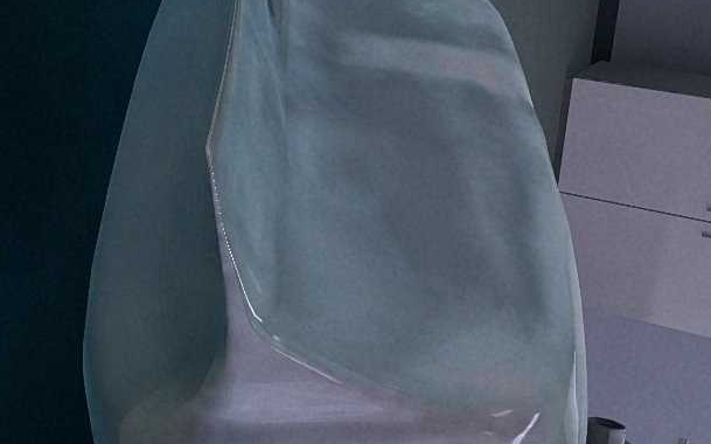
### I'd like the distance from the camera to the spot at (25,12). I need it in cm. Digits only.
16.4

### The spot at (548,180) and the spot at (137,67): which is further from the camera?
spot at (137,67)

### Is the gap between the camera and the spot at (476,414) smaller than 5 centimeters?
No

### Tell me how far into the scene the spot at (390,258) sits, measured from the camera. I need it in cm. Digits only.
10.1

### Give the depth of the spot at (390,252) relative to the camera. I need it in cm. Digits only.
10.2

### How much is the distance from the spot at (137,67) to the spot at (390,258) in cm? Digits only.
11.0

